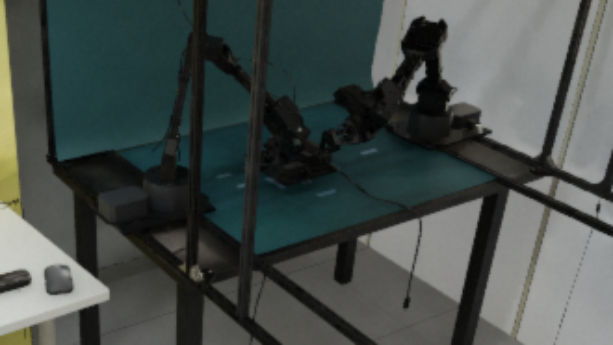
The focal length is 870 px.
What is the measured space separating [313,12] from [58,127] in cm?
92.1

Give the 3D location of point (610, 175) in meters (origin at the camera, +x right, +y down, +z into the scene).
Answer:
(0.794, 0.016, 2.518)

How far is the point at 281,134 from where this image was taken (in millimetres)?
2269

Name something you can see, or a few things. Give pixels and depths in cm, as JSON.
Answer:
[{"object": "long dark rounded bar", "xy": [21, 275], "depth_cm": 191.3}]

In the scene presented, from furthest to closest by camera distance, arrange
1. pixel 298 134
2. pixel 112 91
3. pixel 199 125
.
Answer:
pixel 112 91 → pixel 298 134 → pixel 199 125

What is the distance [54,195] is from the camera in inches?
116.42

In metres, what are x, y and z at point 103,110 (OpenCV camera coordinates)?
(-0.586, -0.183, 2.501)

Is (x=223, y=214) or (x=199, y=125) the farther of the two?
(x=223, y=214)

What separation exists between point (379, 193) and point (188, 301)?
65.0cm

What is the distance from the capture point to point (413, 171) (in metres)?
2.600

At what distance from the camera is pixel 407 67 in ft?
7.935

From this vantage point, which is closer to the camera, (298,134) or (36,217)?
(298,134)

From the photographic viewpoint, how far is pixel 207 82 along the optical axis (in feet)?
8.888

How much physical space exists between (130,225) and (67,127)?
48.2cm

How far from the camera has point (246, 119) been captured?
284.2 cm

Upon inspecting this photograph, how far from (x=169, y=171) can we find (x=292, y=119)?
32.6cm

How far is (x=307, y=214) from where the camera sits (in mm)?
2305

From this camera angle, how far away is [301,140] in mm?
2176
